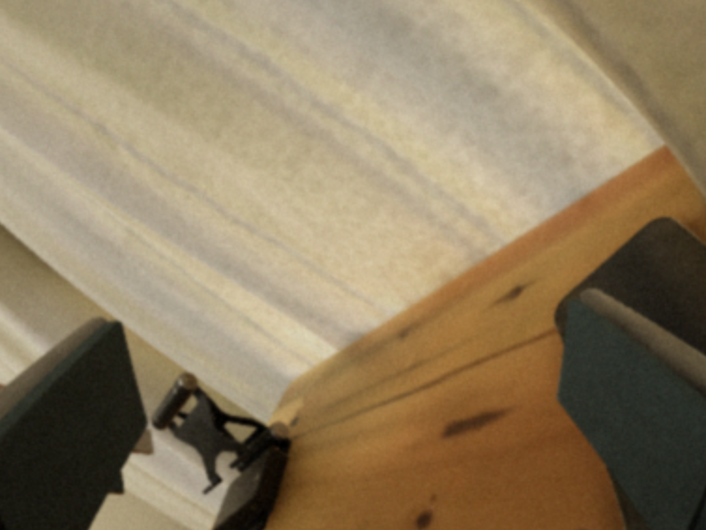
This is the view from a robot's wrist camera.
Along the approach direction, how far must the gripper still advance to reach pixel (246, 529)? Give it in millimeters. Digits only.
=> 238
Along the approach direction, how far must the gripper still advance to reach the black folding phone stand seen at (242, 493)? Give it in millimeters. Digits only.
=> 273
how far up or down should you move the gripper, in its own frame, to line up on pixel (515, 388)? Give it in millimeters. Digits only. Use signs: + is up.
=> -81
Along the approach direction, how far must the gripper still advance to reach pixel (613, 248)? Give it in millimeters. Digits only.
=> 153
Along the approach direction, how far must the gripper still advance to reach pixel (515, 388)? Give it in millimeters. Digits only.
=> 129
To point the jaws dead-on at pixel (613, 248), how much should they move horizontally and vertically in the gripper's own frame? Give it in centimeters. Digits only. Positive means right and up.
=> (14.6, -1.2)
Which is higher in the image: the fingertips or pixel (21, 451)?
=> the fingertips
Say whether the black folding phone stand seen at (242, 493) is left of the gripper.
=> yes
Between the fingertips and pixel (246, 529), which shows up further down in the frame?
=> pixel (246, 529)
